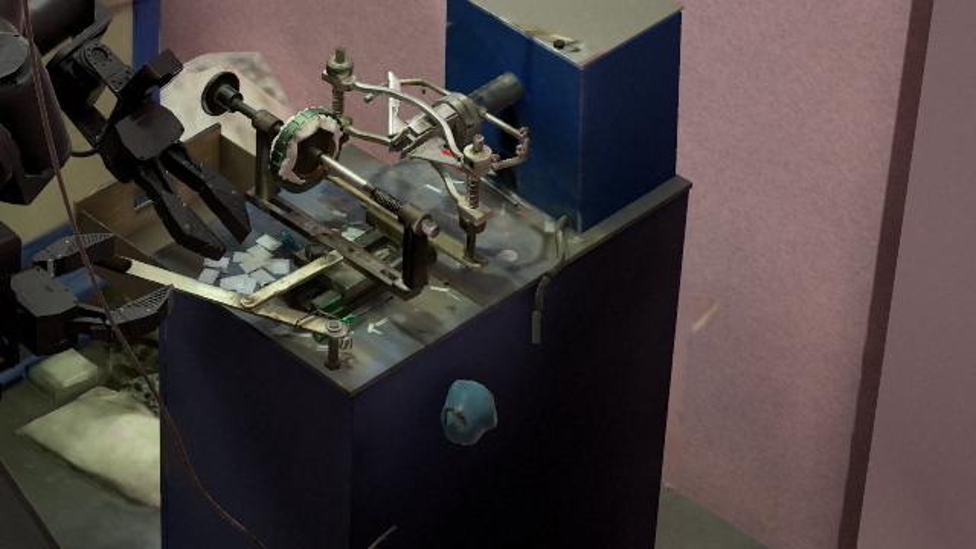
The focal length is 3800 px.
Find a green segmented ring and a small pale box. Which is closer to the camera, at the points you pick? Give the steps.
Green segmented ring: at (305, 134), depth ≈ 413.7 cm
Small pale box: at (63, 383), depth ≈ 525.6 cm
Compare the depths: 413.7 < 525.6
Answer: green segmented ring
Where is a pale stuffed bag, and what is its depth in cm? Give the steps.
Pixel: (96, 423)
Edges: (86, 472), (135, 396)
Size in pixels = √((135 − 86)² + (472 − 396)²) = 90 px
Actual size ≈ 12.8 cm
Distance from the camera = focal length × actual size ÷ size in pixels = 3800 × 12.8 ÷ 90 = 540.4 cm
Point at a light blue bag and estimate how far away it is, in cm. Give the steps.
Pixel: (467, 397)
Edges: (468, 381), (468, 444)
Size in pixels = 444 − 381 = 63 px
Actual size ≈ 7.0 cm
Distance from the camera = focal length × actual size ÷ size in pixels = 3800 × 7.0 ÷ 63 = 422.2 cm
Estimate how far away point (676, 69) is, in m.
4.32
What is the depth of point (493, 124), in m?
4.34
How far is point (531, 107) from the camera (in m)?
4.28
